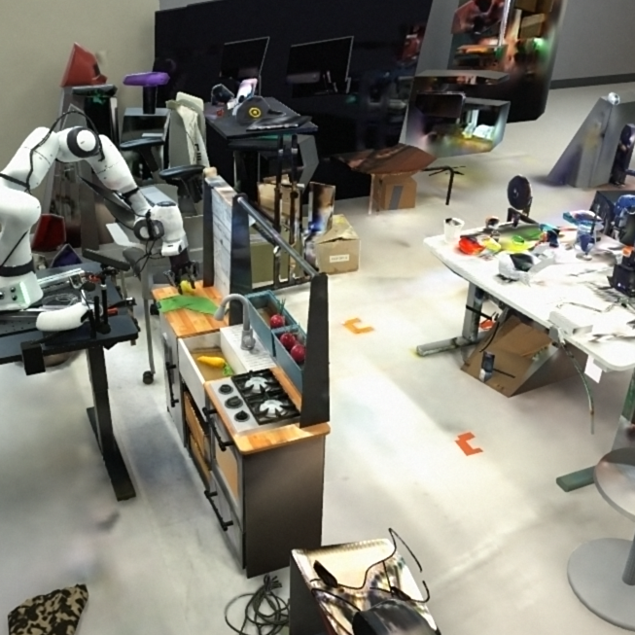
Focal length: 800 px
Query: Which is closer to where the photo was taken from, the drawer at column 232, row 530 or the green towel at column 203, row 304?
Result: drawer
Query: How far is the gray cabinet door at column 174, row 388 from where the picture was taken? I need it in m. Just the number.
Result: 3.15
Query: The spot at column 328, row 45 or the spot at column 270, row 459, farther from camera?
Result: spot at column 328, row 45
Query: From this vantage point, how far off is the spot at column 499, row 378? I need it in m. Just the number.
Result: 3.69
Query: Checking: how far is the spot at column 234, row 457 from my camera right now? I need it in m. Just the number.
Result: 2.49
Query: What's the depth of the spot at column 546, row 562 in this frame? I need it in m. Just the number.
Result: 2.75
